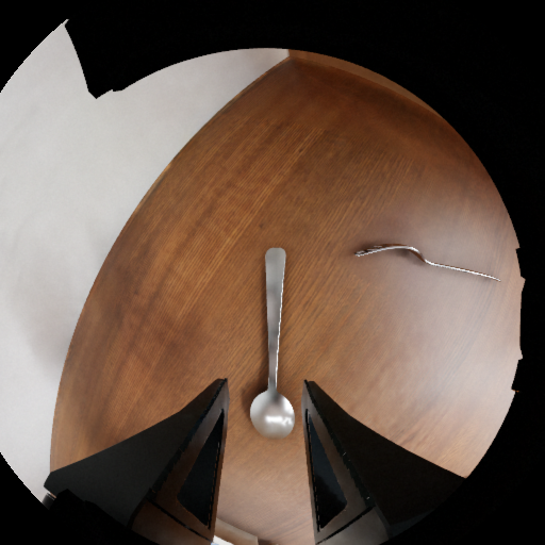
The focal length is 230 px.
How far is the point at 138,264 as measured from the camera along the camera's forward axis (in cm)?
22.7

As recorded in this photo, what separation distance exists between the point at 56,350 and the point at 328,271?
0.38m

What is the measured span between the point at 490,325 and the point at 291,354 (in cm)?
23.2

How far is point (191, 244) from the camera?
22.1cm

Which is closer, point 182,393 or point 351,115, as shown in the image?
point 182,393

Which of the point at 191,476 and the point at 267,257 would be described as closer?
the point at 191,476

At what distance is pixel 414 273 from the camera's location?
18.8cm

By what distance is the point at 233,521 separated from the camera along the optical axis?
0.534 feet

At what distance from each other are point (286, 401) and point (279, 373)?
2.9 cm

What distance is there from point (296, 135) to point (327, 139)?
1.41 inches

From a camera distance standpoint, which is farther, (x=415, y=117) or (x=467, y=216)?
(x=415, y=117)

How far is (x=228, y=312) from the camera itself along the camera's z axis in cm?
20.5

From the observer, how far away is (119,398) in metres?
0.21

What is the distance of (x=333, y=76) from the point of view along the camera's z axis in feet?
0.78

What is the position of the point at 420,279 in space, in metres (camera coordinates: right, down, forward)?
(0.144, 0.007, 0.186)

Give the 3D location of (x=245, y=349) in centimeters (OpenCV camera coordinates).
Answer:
(-2.5, 7.1, 19.8)

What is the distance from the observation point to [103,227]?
0.690 feet

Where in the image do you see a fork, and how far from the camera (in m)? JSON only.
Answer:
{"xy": [466, 270], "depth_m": 0.165}
